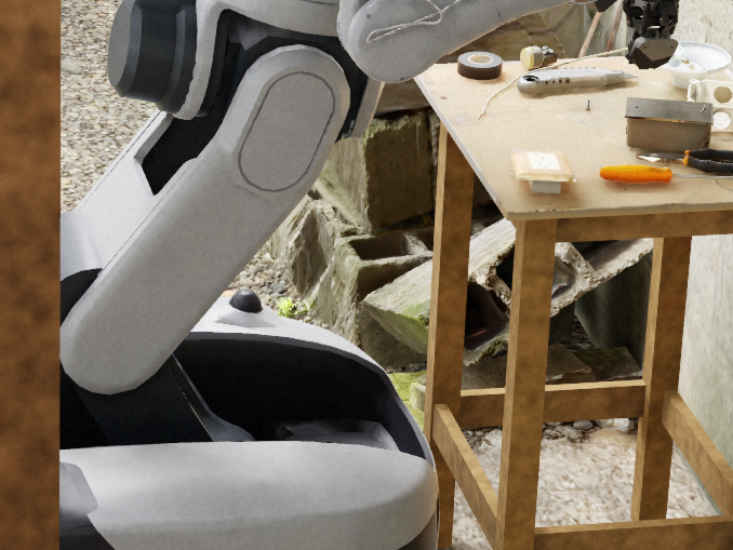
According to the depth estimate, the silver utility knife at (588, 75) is four hundred forty-four centimetres from the camera.
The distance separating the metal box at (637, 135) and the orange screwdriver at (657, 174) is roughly eleven centimetres.
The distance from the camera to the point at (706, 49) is four hundred fifty centimetres.
